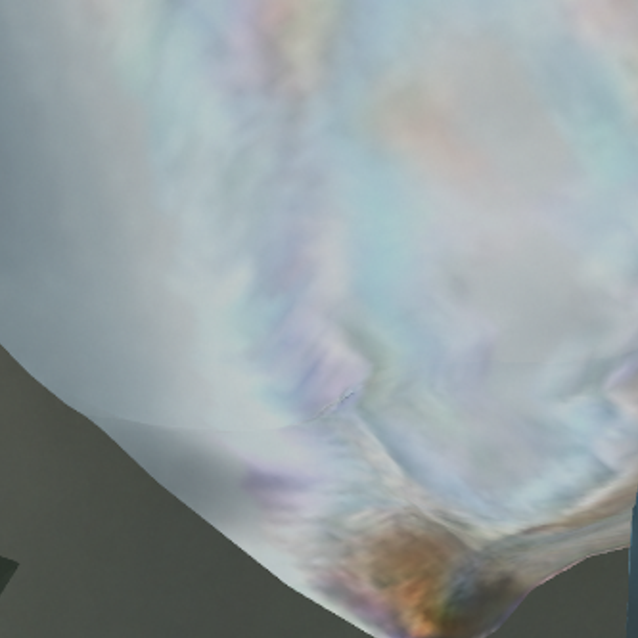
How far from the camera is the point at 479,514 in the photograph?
25.6 centimetres

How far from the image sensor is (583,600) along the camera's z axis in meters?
0.460

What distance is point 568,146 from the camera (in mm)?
190

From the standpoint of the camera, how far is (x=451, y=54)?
191mm

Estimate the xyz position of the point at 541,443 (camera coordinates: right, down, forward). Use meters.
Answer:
(0.030, 0.017, 0.232)

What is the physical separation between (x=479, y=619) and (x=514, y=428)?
74 mm

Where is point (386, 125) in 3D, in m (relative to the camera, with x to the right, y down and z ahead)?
(0.008, -0.022, 0.197)

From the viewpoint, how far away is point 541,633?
463 mm

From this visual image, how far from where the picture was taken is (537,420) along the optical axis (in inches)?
8.94

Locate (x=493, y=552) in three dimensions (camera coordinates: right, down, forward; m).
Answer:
(0.029, 0.038, 0.283)

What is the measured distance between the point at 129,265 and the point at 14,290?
0.107ft

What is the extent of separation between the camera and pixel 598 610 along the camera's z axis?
461mm

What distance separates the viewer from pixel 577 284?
0.204 meters

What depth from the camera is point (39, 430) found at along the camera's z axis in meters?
0.454
